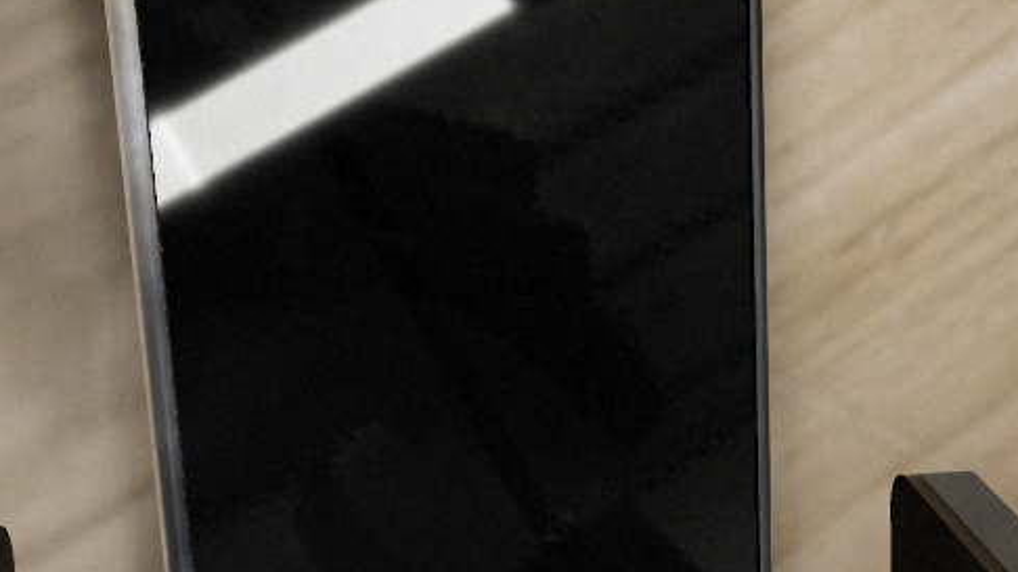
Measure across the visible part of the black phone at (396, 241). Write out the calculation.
Physical size ≈ 7.9 cm
Opposite edges: (130, 247), (766, 235)
Size in the image = √((766 − 130)² + (247 − 235)²) = 636 px
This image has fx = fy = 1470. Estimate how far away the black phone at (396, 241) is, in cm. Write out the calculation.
Distance from the camera = focal length × physical size / size in the image = 1470 × 7.9 / 636 = 18.3 cm
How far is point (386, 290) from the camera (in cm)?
17.3
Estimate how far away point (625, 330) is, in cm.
18.4
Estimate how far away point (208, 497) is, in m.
0.171
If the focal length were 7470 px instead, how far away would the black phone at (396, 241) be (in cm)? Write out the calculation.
Distance from the camera = focal length × physical size / size in the image = 7470 × 7.9 / 636 = 92.8 cm
